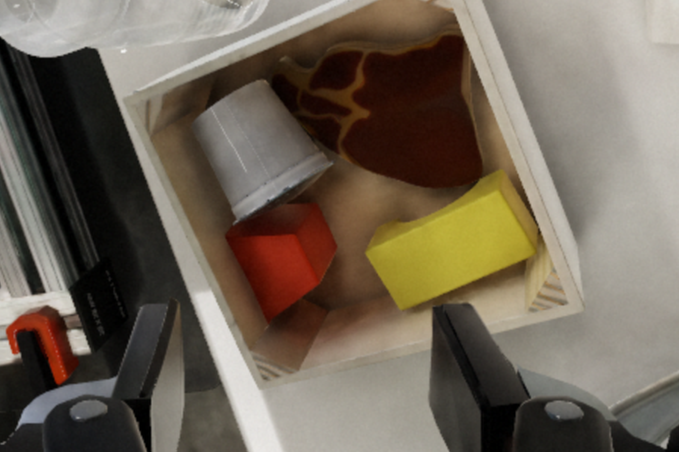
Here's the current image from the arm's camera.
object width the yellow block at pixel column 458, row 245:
1.2 in
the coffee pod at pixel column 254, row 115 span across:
1.6 in
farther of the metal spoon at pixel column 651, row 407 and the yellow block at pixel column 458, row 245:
The yellow block
